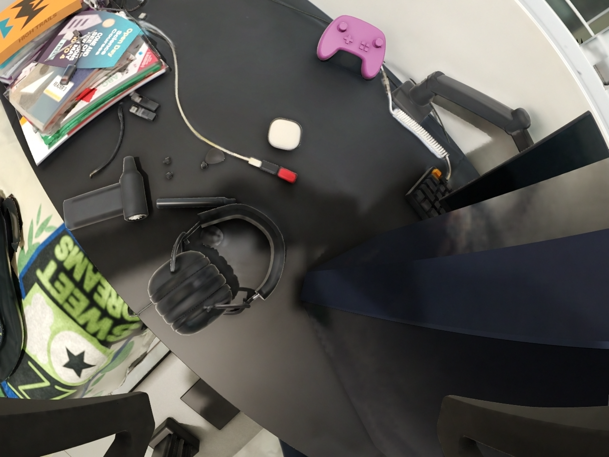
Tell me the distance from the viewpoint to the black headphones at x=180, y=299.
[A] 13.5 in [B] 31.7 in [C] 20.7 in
[A] 13.5 in
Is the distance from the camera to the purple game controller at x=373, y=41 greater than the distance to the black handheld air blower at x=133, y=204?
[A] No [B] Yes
[B] Yes
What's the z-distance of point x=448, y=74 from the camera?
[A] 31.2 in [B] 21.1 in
[B] 21.1 in
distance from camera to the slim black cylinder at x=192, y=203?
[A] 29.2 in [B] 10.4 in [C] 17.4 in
[C] 17.4 in
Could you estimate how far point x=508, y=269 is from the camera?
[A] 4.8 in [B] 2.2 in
[A] 4.8 in
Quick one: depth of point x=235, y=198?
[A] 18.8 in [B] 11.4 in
[A] 18.8 in
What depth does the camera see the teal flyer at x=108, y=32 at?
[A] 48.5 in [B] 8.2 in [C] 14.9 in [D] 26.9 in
[C] 14.9 in
